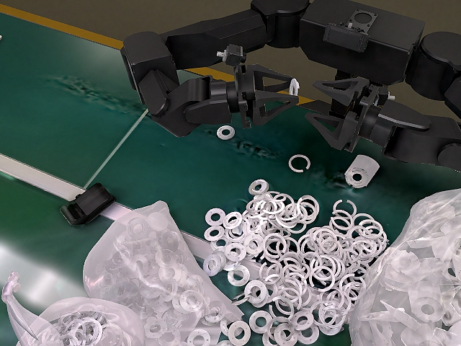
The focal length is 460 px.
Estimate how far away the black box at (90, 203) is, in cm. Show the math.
True span ≈ 10.8 cm
Endpoints: (67, 220), (107, 191)
Apparent span = √((107 − 67)² + (220 − 191)²) = 49 px
Distance = focal length × true span / apparent span = 460 × 10.8 / 49 = 101.4 cm
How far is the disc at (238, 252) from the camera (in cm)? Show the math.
True span ≈ 4.5 cm
Endpoints: (224, 252), (246, 252)
Apparent span = 246 − 224 = 22 px
Distance = focal length × true span / apparent span = 460 × 4.5 / 22 = 94.1 cm
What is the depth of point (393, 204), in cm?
103.7
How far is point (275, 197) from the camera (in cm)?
103.0
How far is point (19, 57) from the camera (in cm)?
139.4
